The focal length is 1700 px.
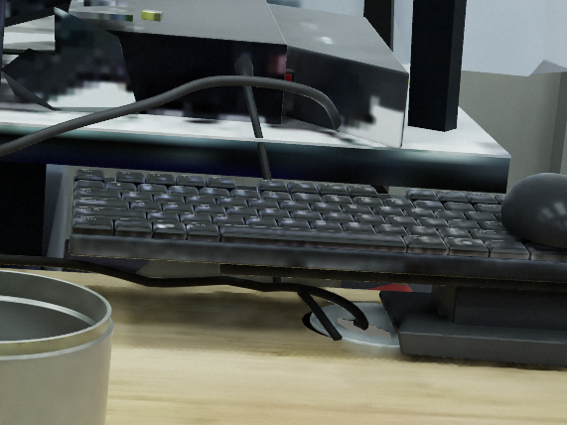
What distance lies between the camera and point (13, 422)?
672 millimetres

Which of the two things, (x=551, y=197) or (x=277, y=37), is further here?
(x=277, y=37)

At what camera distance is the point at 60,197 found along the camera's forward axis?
1904 millimetres

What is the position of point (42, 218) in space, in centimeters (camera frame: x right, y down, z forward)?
(-21.9, 0.6, 153.8)

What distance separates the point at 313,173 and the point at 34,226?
41.2 cm

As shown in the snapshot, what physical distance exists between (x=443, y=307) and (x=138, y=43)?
34.7 cm

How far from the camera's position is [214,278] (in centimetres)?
108.8

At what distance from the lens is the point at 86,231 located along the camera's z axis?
94.7cm

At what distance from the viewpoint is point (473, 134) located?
129.6 cm

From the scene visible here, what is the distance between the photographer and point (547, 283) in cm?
99.4

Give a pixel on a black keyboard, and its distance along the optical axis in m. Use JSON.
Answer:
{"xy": [418, 230], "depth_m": 0.995}

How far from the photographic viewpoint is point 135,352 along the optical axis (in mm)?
954

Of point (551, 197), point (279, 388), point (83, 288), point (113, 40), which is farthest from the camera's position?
point (113, 40)

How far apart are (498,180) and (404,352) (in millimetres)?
277

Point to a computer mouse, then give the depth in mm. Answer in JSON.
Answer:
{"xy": [539, 220], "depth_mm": 975}

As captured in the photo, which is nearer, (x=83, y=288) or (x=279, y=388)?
(x=83, y=288)

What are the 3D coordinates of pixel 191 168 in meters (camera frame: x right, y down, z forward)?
(-0.065, -0.031, 1.202)

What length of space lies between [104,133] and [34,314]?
43.7 cm

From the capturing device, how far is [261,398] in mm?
894
